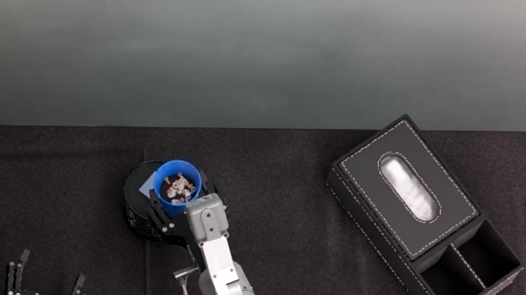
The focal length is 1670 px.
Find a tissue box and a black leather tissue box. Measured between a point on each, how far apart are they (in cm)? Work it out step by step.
Tissue box: pixel (400, 142), depth ≈ 226.5 cm
Black leather tissue box: pixel (469, 263), depth ≈ 231.0 cm
Difference in the image plane ≈ 19.5 cm
Depth difference = 231.0 − 226.5 = 4.5 cm
Distance = √(difference in the image plane² + depth difference²) = √(19.5² + 4.5²) = 20.0 cm
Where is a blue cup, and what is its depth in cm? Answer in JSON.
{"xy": [183, 166], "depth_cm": 214.9}
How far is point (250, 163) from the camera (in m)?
2.352
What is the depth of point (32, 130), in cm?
236.1
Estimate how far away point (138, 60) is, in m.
2.839
